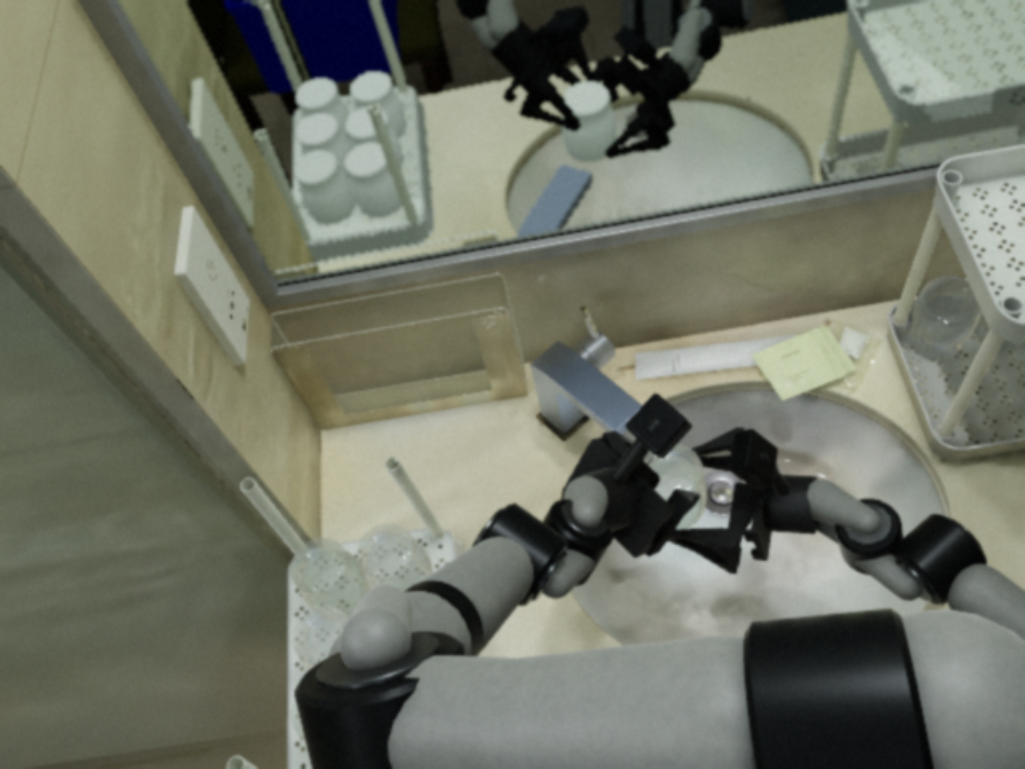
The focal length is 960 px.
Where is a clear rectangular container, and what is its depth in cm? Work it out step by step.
Pixel: (430, 335)
Opposite edges: (285, 374), (517, 333)
Size in pixels = sqrt((517 - 285)^2 + (374 - 333)^2) = 236 px
Real size ≈ 27.3 cm
Distance = focal length * real size / size in pixels = 960 * 27.3 / 236 = 111.1 cm
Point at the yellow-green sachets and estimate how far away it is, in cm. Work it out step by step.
Pixel: (807, 350)
Opposite edges: (765, 378), (831, 352)
Size in pixels = sqrt((831 - 765)^2 + (378 - 352)^2) = 71 px
Real size ≈ 8.5 cm
Distance = focal length * real size / size in pixels = 960 * 8.5 / 71 = 114.9 cm
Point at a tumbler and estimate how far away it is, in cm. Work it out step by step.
Pixel: (936, 324)
Opposite edges: (925, 355), (963, 278)
Size in pixels = sqrt((963 - 925)^2 + (355 - 278)^2) = 86 px
Real size ≈ 9.9 cm
Distance = focal length * real size / size in pixels = 960 * 9.9 / 86 = 110.5 cm
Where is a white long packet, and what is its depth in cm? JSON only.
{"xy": [668, 361], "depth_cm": 119.6}
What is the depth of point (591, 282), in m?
1.109
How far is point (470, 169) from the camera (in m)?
0.947
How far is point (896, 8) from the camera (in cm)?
84.4
